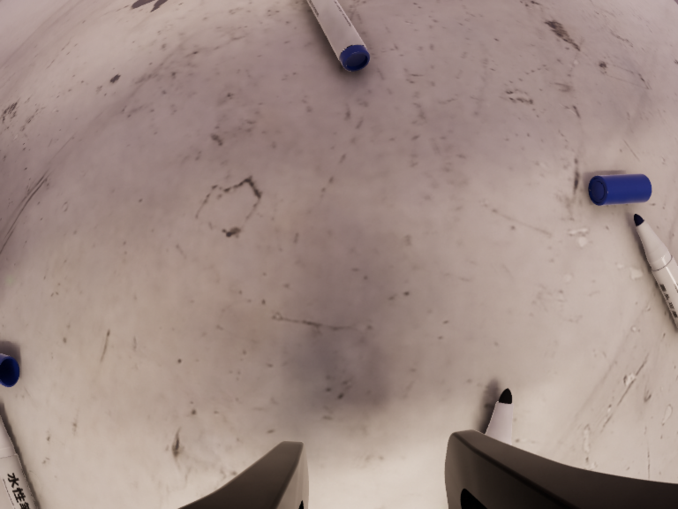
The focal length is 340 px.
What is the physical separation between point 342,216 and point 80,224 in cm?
11.1

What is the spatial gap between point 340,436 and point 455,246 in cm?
7.5

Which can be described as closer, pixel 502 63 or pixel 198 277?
pixel 198 277

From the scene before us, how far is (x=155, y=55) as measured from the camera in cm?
14.0

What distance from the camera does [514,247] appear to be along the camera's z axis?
11.6cm

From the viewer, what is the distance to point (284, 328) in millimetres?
109

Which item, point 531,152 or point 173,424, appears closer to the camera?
point 173,424

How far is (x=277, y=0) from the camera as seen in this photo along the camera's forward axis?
149 mm

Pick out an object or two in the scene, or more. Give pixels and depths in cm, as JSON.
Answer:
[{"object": "blue pen cap", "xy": [636, 191], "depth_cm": 10.9}]

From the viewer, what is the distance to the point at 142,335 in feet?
0.35

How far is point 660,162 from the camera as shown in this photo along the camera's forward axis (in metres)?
0.13

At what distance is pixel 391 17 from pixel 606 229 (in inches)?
5.67

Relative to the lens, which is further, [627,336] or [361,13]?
[361,13]

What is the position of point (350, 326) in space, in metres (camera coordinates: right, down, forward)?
(0.004, 0.023, 0.110)

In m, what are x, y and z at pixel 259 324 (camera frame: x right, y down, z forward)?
(-0.026, 0.023, 0.109)

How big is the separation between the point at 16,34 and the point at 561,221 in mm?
418

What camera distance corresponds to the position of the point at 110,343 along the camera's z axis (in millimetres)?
107

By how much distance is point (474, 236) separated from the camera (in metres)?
0.12
